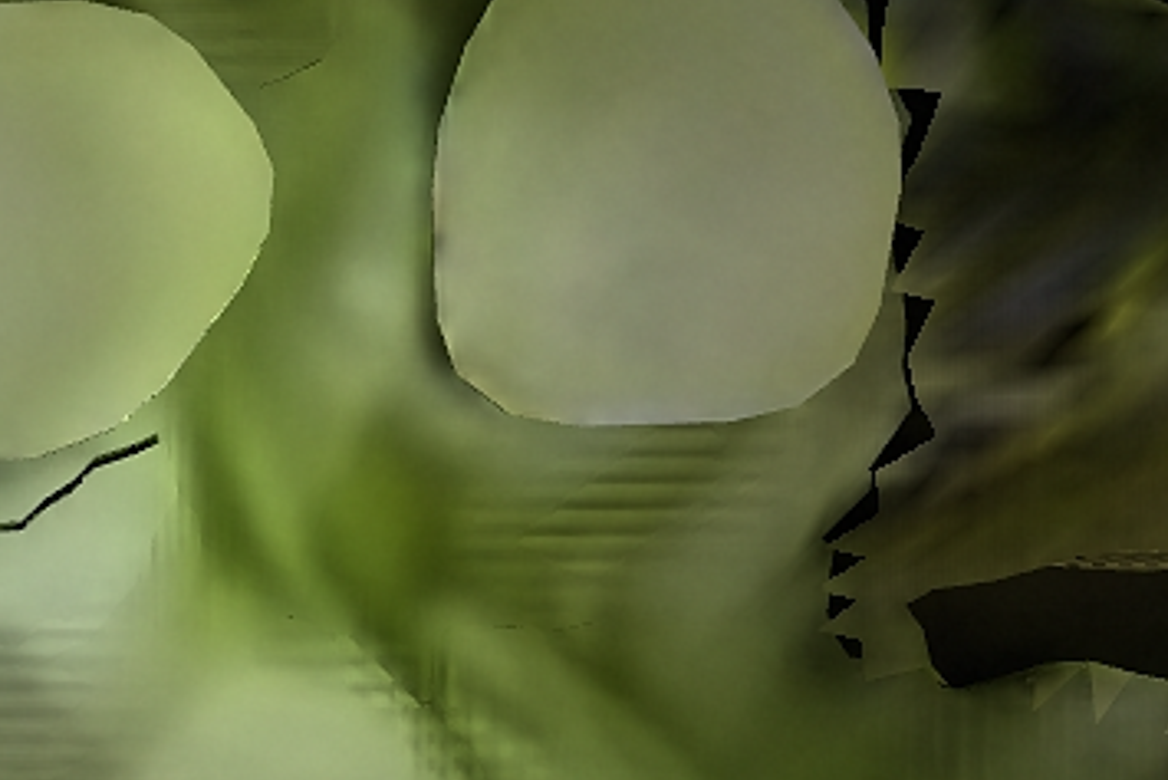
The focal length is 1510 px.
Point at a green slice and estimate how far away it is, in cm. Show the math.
Pixel: (705, 126)
Endpoints: (434, 139), (900, 139)
Size in the image = 900 - 434 = 466 px
True size: about 3.4 cm
Distance from the camera = focal length * true size / size in the image = 1510 * 3.4 / 466 = 11.0 cm
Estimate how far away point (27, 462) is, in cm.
8.9
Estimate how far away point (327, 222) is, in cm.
10.5
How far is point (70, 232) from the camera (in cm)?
9.0
